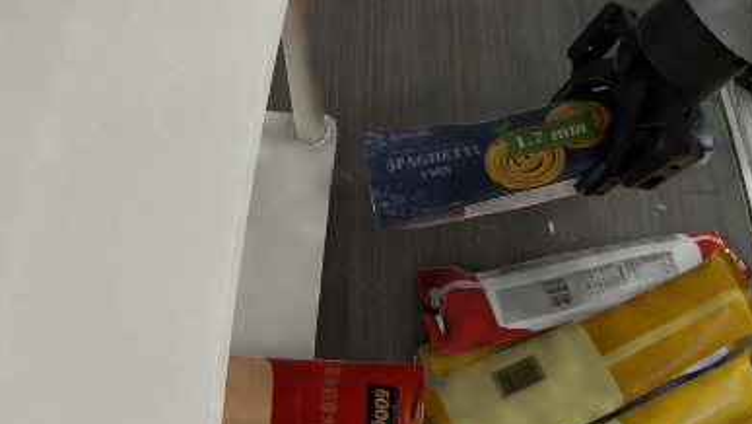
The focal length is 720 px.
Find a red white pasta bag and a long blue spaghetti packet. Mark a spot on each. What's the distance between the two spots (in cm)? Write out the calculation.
Red white pasta bag: pixel (473, 316), depth: about 56.3 cm
Long blue spaghetti packet: pixel (438, 170), depth: about 52.1 cm
Offset across the image: about 11.3 cm
Depth offset = 56.3 - 52.1 = 4.2 cm
Straight-line distance = sqrt(offset across the image^2 + depth offset^2) = sqrt(11.3^2 + 4.2^2) = 12.1 cm
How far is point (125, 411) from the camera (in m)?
0.201
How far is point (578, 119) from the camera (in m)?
0.534
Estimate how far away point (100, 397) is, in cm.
20.1
